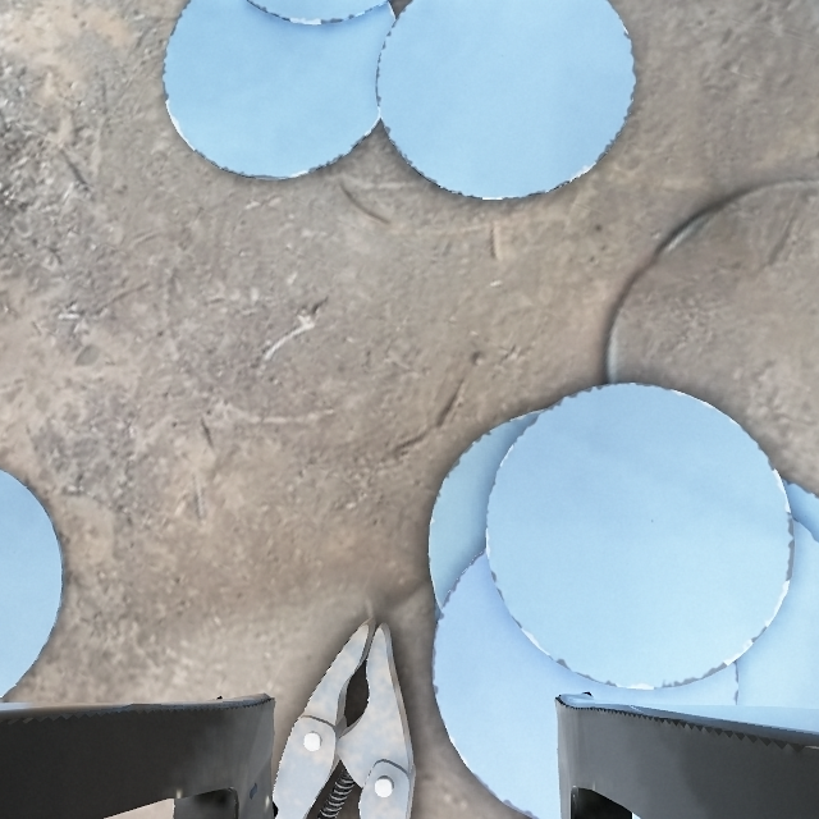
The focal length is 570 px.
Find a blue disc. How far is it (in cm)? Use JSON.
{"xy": [452, 119], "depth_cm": 25.9}
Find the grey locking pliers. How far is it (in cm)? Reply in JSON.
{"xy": [389, 779], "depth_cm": 22.0}
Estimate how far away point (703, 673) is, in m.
0.21
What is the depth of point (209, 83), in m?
0.27
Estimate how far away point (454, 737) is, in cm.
22.4
